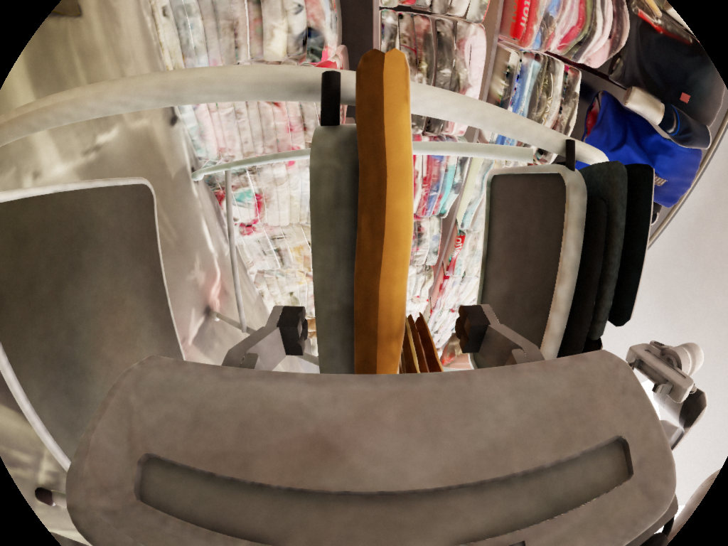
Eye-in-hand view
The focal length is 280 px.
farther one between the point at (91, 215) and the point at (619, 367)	The point at (91, 215).
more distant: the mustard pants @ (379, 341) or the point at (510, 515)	The mustard pants @ (379, 341).
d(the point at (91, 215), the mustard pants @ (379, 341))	304 millimetres.
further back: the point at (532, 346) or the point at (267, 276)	The point at (267, 276).
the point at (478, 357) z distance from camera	521 millimetres.
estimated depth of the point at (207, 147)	644 millimetres.
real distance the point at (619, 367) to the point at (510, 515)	74 millimetres.
